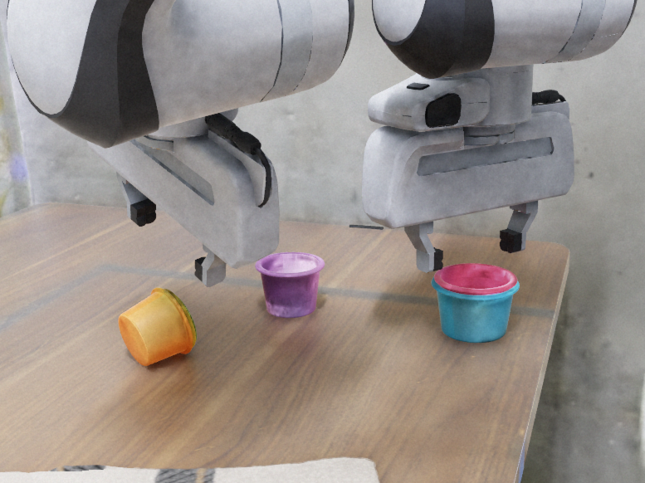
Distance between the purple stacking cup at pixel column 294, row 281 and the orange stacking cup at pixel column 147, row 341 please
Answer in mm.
154 mm

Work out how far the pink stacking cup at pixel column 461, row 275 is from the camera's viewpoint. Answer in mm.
731 mm

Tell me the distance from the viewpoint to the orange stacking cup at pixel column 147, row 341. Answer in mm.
639 mm

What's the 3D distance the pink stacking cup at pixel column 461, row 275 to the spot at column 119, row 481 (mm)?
359 mm

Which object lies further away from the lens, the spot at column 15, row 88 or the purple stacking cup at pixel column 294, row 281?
the spot at column 15, row 88

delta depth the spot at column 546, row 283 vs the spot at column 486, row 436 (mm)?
272 mm

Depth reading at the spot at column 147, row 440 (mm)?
557 mm

